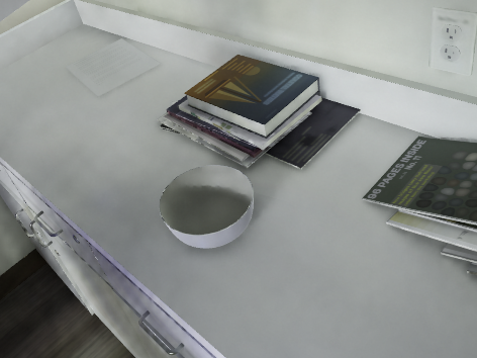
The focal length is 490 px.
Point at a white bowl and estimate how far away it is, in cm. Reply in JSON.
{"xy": [191, 209], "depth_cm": 94.1}
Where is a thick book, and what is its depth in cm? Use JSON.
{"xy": [257, 92], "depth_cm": 107.4}
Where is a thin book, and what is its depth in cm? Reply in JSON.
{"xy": [227, 127], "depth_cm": 105.7}
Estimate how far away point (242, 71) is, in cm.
115.8
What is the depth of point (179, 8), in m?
1.371
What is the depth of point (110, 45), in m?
1.639
